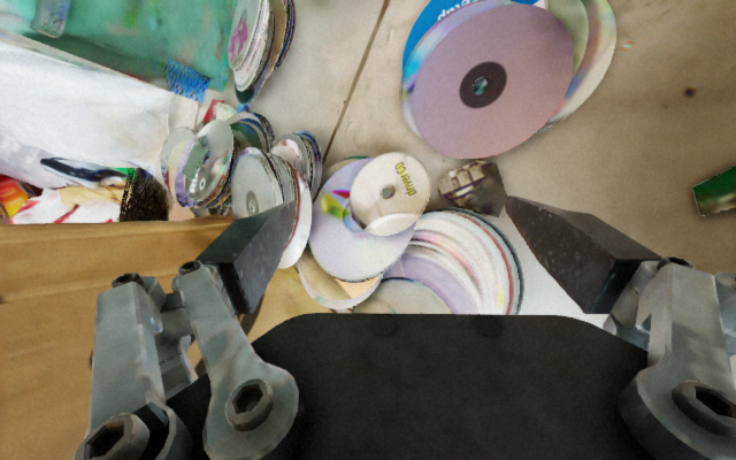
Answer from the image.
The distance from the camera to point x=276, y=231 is 10.1 centimetres.
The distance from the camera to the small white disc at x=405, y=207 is 21.9 centimetres.
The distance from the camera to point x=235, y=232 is 8.5 centimetres.
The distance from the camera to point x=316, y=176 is 28.7 centimetres.
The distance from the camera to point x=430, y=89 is 23.8 centimetres.
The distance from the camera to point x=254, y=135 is 37.1 centimetres.
